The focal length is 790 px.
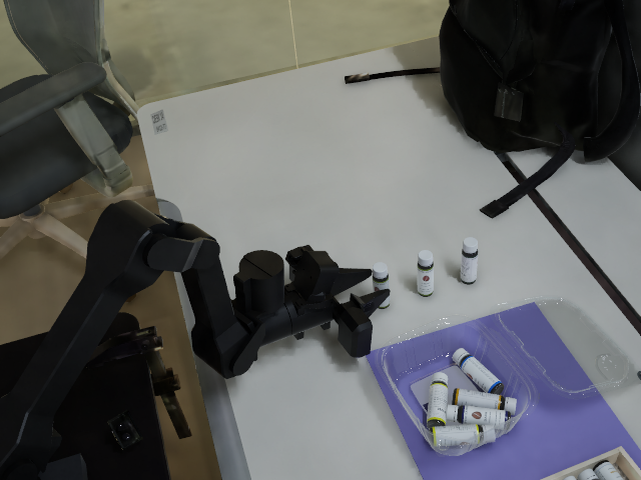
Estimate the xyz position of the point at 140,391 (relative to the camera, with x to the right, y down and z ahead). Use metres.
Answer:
(-0.241, 0.203, 1.059)

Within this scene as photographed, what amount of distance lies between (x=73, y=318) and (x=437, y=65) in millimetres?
1056

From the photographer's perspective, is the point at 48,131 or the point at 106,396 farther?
the point at 48,131

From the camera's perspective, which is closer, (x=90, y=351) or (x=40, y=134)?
(x=90, y=351)

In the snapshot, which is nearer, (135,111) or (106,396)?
(106,396)

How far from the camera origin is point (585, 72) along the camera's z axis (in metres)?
1.254

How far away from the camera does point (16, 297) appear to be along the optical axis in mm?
2258

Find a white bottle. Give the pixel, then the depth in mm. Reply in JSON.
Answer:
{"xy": [481, 373], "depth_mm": 1022}

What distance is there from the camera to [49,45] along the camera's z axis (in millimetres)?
2201

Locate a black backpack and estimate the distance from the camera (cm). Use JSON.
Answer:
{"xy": [499, 69], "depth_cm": 126.3}

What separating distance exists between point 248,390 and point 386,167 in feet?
1.679

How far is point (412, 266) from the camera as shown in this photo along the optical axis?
3.973 ft

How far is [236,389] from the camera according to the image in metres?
1.070

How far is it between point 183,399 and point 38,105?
77.6 cm

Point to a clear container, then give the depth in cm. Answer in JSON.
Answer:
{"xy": [562, 336], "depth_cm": 106.3}

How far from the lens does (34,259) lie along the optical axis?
93.29 inches

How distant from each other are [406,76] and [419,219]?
1.430ft

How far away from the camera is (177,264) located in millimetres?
818

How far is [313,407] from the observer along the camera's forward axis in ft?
3.406

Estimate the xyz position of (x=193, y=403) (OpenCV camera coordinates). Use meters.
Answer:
(-0.311, 0.401, 1.937)
